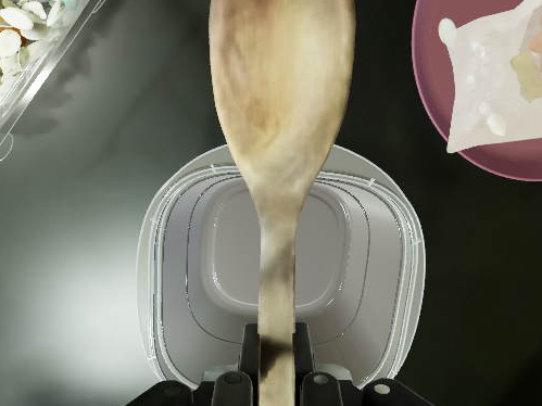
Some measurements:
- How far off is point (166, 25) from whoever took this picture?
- 30.6 cm.
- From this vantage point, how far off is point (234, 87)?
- 15.9 cm.
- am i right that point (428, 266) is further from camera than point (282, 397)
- Yes.
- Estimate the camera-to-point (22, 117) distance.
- 31.7 cm.
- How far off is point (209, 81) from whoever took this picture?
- 31.5 cm.
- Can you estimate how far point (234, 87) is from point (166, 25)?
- 17.3 cm.
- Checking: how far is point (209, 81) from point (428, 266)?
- 20.6 cm.
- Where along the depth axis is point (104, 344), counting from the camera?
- 36.0 cm.
